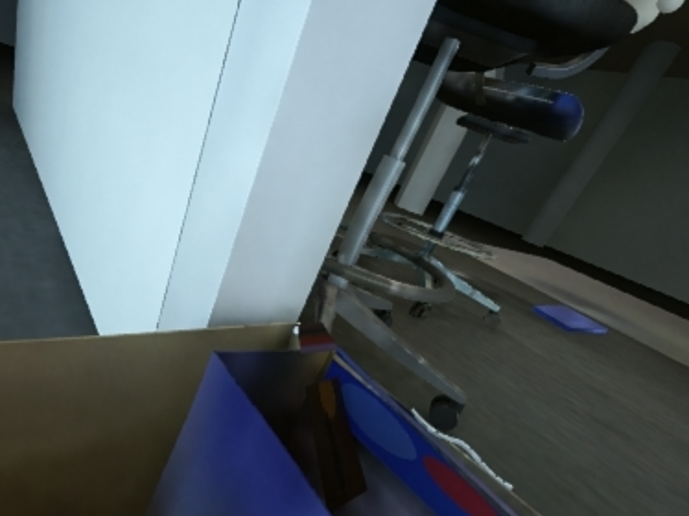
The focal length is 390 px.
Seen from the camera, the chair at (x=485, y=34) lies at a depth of seventy-four centimetres.
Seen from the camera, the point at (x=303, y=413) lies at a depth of forty centimetres.
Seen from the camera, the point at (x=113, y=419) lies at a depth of twenty-nine centimetres.
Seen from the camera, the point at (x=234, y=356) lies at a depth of twenty-seven centimetres.
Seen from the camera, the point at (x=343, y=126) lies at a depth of thirty-six centimetres.
